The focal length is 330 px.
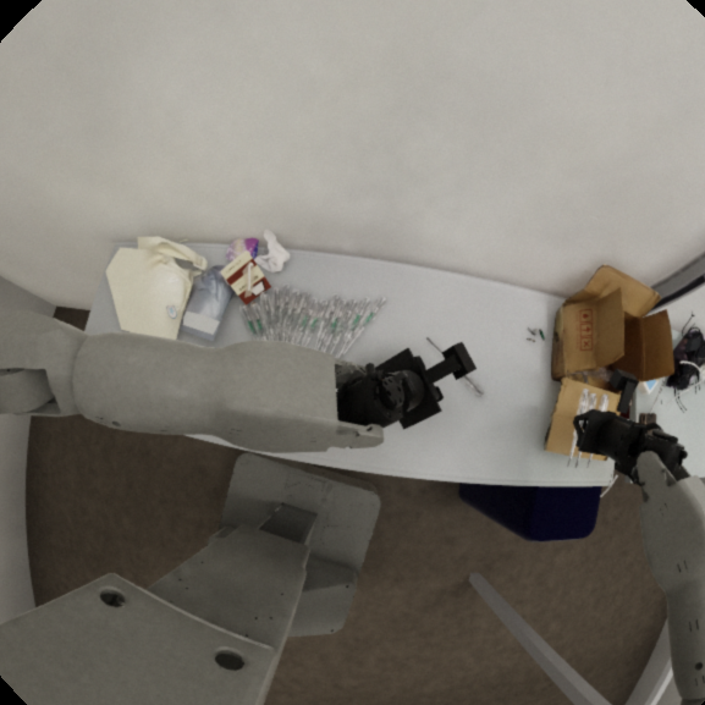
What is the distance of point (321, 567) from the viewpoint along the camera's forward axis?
2.853ft

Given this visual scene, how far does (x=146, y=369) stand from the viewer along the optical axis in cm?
26.9

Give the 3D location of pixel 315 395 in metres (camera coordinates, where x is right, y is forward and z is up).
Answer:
(-0.035, 0.314, -0.041)

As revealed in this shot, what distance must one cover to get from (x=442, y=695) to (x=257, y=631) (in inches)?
62.12

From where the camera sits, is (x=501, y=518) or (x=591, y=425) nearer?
(x=591, y=425)

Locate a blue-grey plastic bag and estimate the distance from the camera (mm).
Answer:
[199,308], 577 mm

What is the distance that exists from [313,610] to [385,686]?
0.876 meters

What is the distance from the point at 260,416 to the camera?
0.936ft

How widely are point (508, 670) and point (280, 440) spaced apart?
5.959ft

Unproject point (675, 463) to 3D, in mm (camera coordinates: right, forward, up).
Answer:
(390, 250, -133)

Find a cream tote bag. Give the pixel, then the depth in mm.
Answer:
[149, 282], 554 mm

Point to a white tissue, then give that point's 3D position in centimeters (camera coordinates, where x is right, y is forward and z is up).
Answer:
(279, 254), at (-13.9, 60.2, 18.5)

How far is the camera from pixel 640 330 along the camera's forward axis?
0.474 m

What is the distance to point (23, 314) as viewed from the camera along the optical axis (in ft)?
0.826

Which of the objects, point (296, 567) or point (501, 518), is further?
point (501, 518)

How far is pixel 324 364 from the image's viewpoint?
13.59 inches

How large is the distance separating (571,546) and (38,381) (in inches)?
72.35

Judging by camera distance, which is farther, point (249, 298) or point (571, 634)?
point (571, 634)

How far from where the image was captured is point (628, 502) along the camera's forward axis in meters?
1.153

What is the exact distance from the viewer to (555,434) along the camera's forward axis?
518 mm
